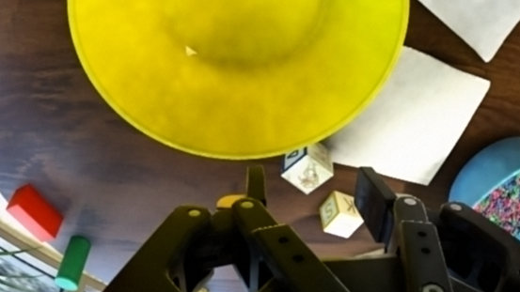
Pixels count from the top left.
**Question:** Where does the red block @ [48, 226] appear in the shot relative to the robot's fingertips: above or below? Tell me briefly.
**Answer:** In the shot, the red block @ [48, 226] is below the robot's fingertips.

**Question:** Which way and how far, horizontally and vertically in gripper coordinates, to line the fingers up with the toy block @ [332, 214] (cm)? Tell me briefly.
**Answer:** Move the gripper 5.0 centimetres right and 9.2 centimetres down.

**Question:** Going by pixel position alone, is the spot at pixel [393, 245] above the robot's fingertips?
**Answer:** No.

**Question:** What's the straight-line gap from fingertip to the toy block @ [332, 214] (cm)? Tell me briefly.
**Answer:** Around 16.2 centimetres, I'd say.

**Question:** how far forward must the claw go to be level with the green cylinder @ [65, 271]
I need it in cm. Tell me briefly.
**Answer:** About 12.5 centimetres along the axis.

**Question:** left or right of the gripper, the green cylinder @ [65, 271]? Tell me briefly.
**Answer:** left

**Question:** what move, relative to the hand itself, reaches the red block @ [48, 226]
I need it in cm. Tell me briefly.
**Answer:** It needs 24.6 centimetres left, 11.6 centimetres down and 13.6 centimetres forward.

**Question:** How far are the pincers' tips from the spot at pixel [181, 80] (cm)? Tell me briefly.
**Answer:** Roughly 11.2 centimetres.

